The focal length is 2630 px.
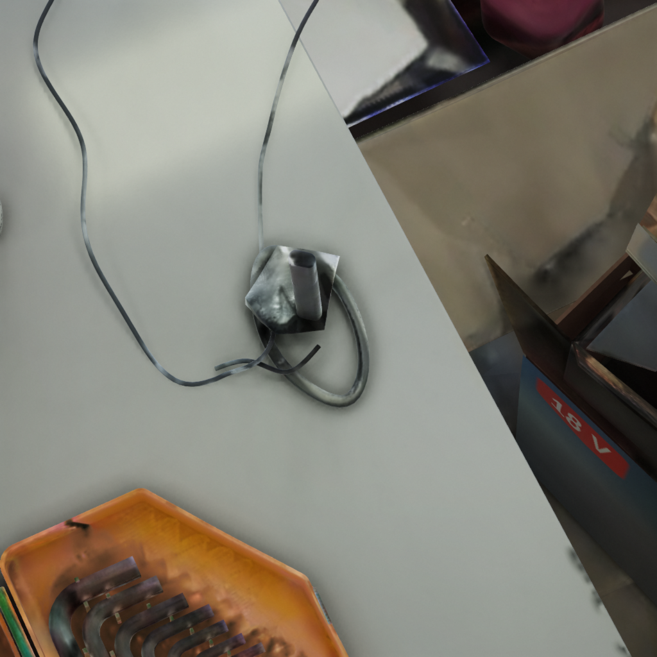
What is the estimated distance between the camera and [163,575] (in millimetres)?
1247

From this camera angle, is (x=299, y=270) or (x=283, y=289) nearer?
(x=299, y=270)

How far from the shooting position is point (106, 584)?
1.233 meters

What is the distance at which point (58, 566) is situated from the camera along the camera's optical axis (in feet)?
4.094

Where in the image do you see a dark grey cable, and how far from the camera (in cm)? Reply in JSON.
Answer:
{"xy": [160, 367], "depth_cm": 128.2}

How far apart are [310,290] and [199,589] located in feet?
0.505

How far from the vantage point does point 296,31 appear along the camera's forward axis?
1.333 meters

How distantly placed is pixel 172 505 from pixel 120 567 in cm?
3.8

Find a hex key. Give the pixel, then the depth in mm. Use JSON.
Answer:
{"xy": [59, 607], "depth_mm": 1228}

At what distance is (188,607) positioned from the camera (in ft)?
4.074

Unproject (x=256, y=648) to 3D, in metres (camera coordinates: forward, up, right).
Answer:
(1.223, -0.149, -0.033)

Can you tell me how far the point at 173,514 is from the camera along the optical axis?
1.250 m

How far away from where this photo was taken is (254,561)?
1.247 m

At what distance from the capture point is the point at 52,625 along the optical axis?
1227mm

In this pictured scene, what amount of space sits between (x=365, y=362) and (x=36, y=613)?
199mm

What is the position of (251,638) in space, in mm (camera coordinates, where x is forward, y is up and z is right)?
(1237, -146, -36)

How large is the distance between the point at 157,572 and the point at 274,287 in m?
0.149
